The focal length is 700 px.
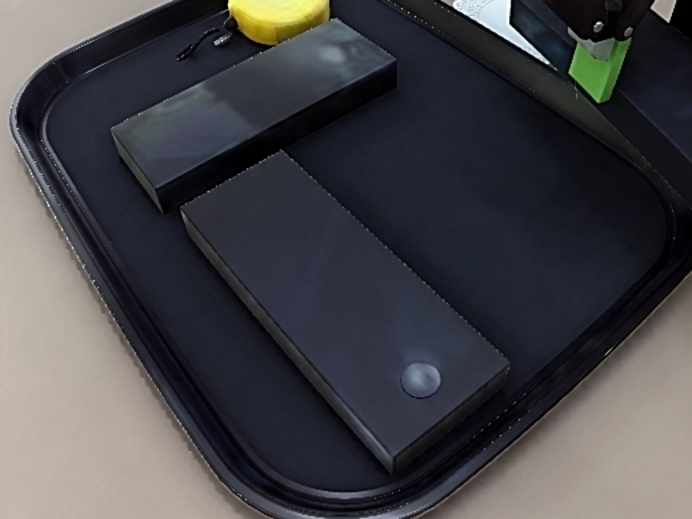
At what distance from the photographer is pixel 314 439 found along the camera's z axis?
0.266 metres

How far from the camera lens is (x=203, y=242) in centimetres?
30.9

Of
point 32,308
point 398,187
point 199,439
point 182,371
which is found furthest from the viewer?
point 398,187

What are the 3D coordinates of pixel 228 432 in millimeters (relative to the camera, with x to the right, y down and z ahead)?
(-45, 69, 269)

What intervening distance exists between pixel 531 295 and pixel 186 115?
7.70 inches

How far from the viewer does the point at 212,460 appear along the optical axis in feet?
0.810

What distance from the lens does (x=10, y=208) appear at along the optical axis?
35.1 cm

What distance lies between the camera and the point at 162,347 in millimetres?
288

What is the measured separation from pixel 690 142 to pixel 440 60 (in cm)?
18.2

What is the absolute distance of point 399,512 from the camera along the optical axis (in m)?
0.233

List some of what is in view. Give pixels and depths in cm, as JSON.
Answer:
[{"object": "black bar", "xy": [688, 138], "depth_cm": 26.1}]

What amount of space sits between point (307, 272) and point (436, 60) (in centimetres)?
18.2

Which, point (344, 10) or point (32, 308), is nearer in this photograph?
point (32, 308)

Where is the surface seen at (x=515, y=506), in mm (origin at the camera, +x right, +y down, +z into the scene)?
(63, 93, 249)

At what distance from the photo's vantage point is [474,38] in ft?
1.323

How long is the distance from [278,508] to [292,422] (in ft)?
0.141

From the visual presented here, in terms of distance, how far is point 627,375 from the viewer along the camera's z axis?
0.911ft

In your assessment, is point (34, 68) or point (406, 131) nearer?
point (406, 131)
